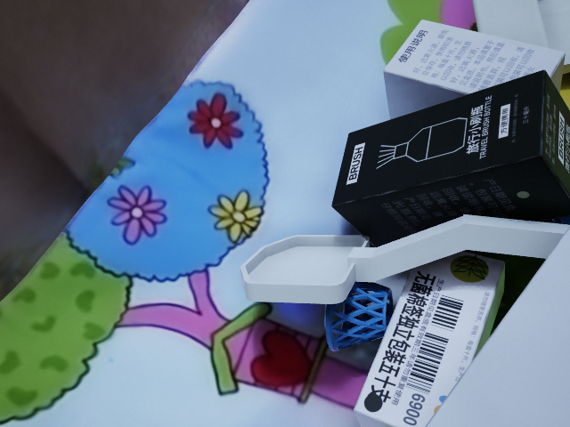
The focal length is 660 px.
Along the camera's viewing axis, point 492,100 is twenty-four centimetres out.
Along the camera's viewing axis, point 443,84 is twenty-eight centimetres out.
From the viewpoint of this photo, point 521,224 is twenty-three centimetres away.
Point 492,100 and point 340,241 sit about eight centimetres from each other.
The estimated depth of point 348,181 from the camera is twenty-six centimetres.
